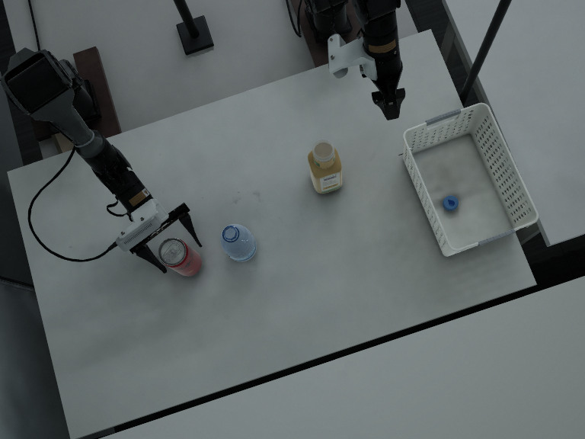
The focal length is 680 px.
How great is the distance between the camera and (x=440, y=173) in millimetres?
1426

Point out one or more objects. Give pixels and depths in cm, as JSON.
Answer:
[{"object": "clear water bottle", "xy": [234, 238], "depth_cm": 127.8}, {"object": "white basket", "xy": [472, 181], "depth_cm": 141.6}, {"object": "red soda can", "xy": [184, 260], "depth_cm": 128.7}, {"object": "yellow drink bottle", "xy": [329, 176], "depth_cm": 131.9}]

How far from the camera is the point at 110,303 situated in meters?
1.42

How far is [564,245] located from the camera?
6.894ft

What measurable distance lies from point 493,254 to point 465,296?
10.3 centimetres

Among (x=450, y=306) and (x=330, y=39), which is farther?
(x=450, y=306)

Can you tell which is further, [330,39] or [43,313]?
[43,313]

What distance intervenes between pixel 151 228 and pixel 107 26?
0.60m

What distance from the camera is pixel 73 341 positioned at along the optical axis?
141.1 centimetres

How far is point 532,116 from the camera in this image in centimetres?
143.5

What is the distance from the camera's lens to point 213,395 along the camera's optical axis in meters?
2.08

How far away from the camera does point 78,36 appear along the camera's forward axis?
1.61 metres

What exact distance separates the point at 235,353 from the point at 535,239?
3.810 ft

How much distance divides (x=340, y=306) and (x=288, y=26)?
665mm

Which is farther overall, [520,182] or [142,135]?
[142,135]

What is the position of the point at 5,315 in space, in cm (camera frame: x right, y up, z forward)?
(-68.3, -23.0, 161.0)

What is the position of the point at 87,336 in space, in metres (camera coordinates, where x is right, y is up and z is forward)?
(-0.429, -0.244, 1.411)

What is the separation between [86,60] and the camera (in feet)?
5.16
